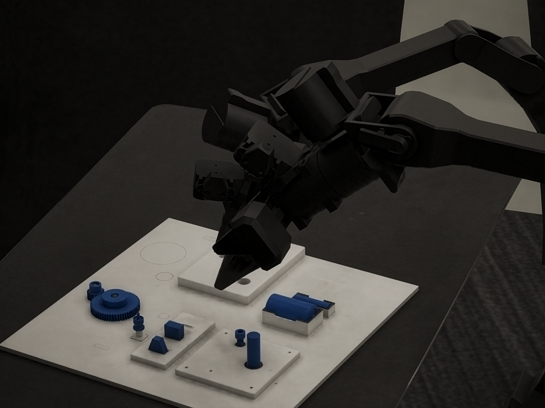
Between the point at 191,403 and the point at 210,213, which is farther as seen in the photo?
the point at 210,213

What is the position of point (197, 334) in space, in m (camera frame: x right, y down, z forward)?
(-0.092, 0.161, 2.413)

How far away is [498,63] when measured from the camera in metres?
2.282

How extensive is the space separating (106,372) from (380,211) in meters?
0.550

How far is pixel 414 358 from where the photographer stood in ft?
7.833

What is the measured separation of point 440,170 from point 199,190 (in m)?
0.653

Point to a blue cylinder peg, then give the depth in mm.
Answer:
(252,359), 2338 mm

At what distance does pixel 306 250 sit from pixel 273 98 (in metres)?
0.412

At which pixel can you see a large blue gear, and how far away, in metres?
[104, 306], 2.471 metres

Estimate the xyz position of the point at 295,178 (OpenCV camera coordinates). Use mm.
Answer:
(24, -26, 1990)

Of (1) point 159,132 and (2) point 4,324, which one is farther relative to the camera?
(1) point 159,132

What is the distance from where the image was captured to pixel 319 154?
1.981 meters

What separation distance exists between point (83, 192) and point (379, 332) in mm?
560

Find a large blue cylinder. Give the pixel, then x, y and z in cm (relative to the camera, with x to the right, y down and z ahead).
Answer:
(285, 310), at (1.6, 13.2, 243.0)

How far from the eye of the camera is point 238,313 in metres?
2.475

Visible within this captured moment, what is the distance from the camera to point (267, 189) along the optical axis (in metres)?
1.996

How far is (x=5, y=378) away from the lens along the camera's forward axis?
7.737 ft

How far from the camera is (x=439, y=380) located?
3717mm

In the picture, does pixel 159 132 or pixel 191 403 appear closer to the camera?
pixel 191 403

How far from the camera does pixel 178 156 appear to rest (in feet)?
9.485
